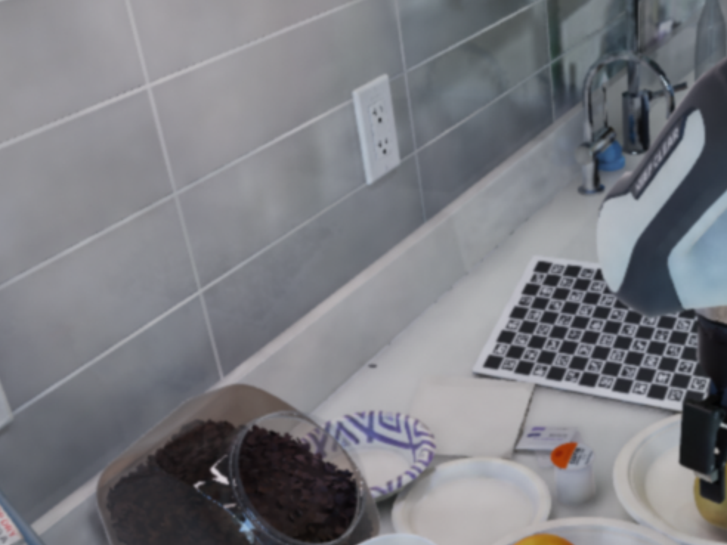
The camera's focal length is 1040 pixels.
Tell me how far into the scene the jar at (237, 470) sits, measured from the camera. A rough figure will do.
80 cm

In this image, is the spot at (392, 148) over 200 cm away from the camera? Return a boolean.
False

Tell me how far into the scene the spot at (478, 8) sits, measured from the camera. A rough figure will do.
140 cm

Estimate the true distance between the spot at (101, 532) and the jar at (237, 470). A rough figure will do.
22 cm

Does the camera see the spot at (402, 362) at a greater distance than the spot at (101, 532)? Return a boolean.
True

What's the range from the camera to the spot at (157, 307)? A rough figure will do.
99 cm

